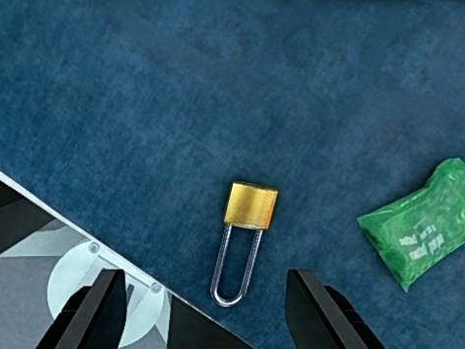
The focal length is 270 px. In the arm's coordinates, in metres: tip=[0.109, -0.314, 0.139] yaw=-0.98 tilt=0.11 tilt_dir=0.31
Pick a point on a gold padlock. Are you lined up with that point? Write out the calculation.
Gold padlock: pixel (259, 199)
Where the gripper would land: (195, 198)
Gap right in the image ~ 0.050 m
Gap up in the image ~ 0.003 m
Image right, in the arm's axes = (cos(yaw), sin(yaw)) = (cos(-0.98), sin(-0.98)) = (0.557, -0.830)
Image up, in the arm's axes = (-sin(yaw), cos(yaw)) = (0.830, 0.557)
Move = gap right * image right + gap up * image up = 0.050 * (0.557, -0.830) + 0.003 * (0.830, 0.557) = (0.030, -0.040) m
Goal = tip + move = (0.109, -0.314) + (0.030, -0.040) = (0.139, -0.354) m
Distance to move = sqrt(0.030**2 + (-0.040)**2) = 0.050 m
Lined up (within 0.02 m)? 0.050 >= 0.02, so no
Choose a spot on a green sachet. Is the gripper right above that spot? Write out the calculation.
Green sachet: pixel (391, 228)
Where the gripper would land: (195, 198)
Gap right in the image ~ 0.162 m
Gap up in the image ~ -0.023 m
Image right, in the arm's axes = (cos(yaw), sin(yaw)) = (cos(-0.98), sin(-0.98)) = (0.557, -0.830)
Image up, in the arm's axes = (-sin(yaw), cos(yaw)) = (0.830, 0.557)
Move = gap right * image right + gap up * image up = 0.162 * (0.557, -0.830) + (-0.023) * (0.830, 0.557) = (0.071, -0.147) m
Goal = tip + move = (0.109, -0.314) + (0.071, -0.147) = (0.180, -0.461) m
Distance to move = sqrt(0.071**2 + (-0.147)**2) = 0.163 m
Lined up (within 0.02 m)? 0.163 >= 0.02, so no
